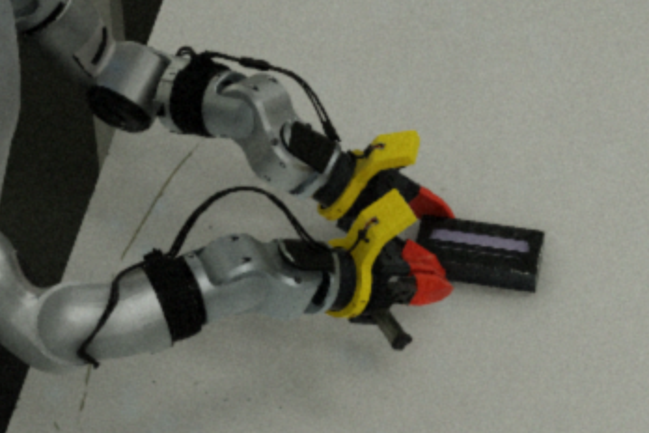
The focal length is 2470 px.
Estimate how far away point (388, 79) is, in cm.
237.7
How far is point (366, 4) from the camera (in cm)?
244.8
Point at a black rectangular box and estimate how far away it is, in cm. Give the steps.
Location: (465, 243)
Edges: (474, 283), (483, 222)
Size in the image = sqrt((483 - 474)^2 + (283 - 222)^2) = 62 px
True size: about 5.8 cm
Depth = focal length * true size / size in the image = 2470 * 5.8 / 62 = 231.1 cm
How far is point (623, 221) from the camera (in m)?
2.259
